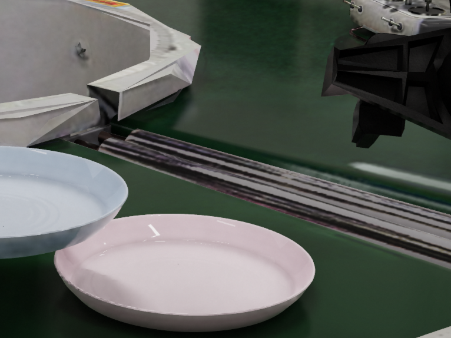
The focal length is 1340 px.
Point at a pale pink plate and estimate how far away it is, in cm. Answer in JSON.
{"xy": [174, 250], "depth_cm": 98.4}
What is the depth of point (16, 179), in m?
0.91
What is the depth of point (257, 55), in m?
1.58
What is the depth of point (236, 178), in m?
1.15
